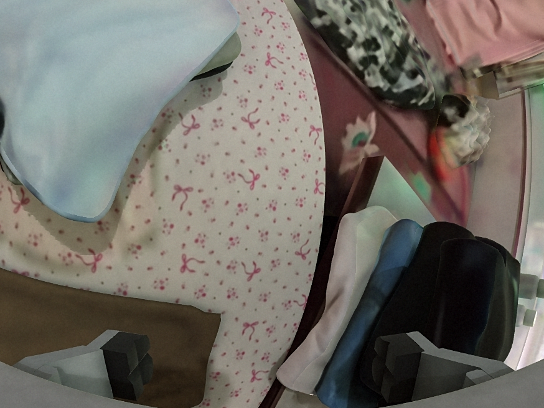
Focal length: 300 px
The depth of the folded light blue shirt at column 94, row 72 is 19.5 centimeters.
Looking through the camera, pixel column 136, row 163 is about 29.9 centimeters away.
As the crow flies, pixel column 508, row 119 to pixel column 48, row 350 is 146.4 centimeters.
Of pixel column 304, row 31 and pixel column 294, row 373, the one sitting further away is pixel column 304, row 31.
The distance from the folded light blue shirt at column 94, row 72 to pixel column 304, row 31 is 42.7 centimeters.
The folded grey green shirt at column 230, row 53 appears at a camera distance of 27.7 centimeters.
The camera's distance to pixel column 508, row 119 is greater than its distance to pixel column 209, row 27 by 64.3 centimeters.
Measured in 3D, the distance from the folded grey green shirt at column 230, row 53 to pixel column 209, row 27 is 3.7 centimeters.
